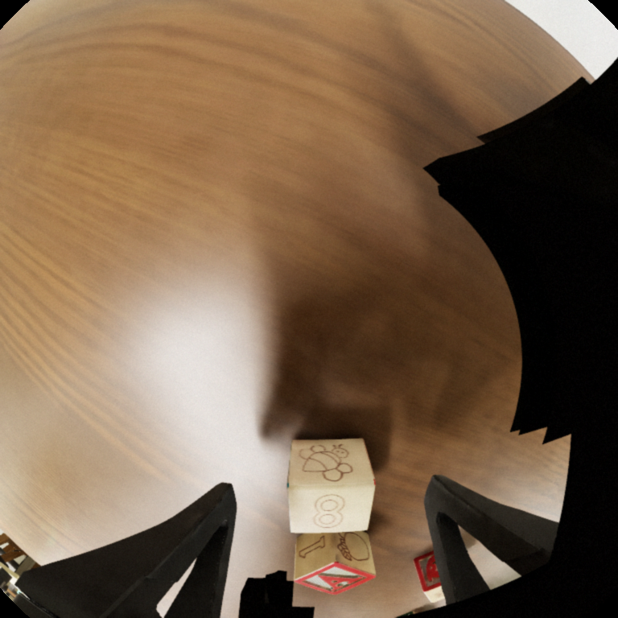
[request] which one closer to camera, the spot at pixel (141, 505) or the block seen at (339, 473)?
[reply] block seen at (339, 473)
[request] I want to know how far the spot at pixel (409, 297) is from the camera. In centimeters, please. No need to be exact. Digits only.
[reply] 10
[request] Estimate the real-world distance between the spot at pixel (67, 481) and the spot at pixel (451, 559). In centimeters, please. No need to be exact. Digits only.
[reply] 23
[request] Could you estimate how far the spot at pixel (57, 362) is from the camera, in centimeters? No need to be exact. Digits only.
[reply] 11
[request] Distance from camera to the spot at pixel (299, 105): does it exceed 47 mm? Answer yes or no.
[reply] Yes.
